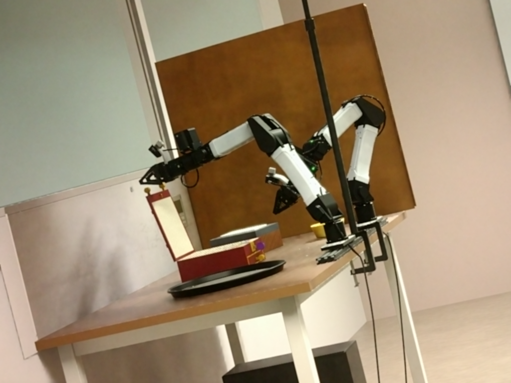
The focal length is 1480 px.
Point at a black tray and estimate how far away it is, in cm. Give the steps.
Location: (225, 277)
Endpoints: (169, 293), (283, 265)
Span in the image = √((283 − 169)² + (293 − 265)²) = 117 px
True span ≈ 34.2 cm
Depth = focal length × true span ÷ span in the image = 1480 × 34.2 ÷ 117 = 432.6 cm
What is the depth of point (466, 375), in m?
5.960
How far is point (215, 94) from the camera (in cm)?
560.0
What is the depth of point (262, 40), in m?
5.515
